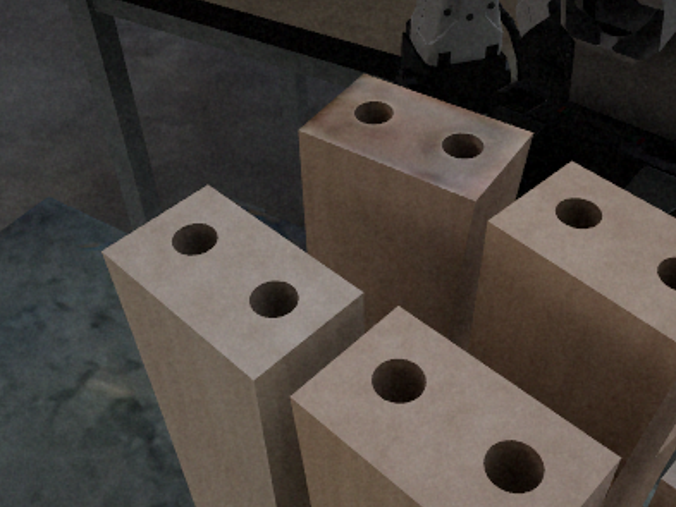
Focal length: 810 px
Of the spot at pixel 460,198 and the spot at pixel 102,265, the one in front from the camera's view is the spot at pixel 460,198.
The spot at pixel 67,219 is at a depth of 0.75 m.
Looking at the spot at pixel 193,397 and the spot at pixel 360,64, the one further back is the spot at pixel 360,64.
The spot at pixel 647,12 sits 0.26 m from the camera.
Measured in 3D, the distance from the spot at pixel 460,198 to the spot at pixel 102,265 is 0.58 m.
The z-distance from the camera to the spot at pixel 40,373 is 0.63 m.
